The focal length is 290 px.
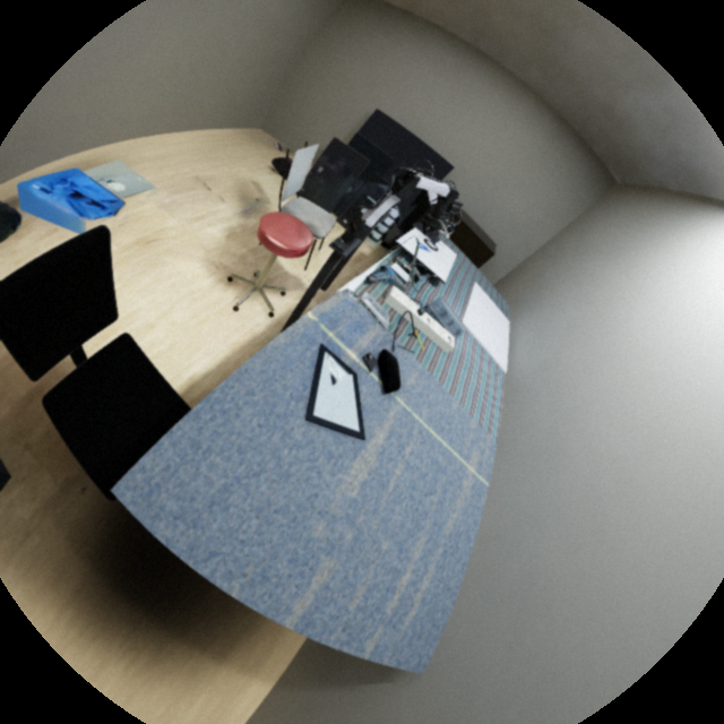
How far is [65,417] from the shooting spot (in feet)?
1.919

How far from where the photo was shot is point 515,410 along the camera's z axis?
135.2 centimetres

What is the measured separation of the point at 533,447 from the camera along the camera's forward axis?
1050 mm

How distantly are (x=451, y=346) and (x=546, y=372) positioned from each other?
577 mm

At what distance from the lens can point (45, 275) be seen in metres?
0.376

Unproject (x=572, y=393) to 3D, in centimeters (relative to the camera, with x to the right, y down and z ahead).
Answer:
(94.3, 13.9, 105.6)

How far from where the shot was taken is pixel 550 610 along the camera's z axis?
460 millimetres

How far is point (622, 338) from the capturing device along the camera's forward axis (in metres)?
0.948

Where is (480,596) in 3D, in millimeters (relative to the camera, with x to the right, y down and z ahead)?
(388, 770, 678)

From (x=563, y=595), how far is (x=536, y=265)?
298.6cm

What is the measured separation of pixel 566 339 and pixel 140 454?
6.631 ft

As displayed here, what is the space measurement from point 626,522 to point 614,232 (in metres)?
2.197

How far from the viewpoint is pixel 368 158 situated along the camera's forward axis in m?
2.494

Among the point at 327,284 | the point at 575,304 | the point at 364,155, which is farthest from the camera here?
the point at 364,155

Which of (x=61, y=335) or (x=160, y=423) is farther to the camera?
(x=160, y=423)

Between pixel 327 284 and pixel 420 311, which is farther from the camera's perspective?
pixel 327 284

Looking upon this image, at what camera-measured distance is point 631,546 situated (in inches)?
15.99
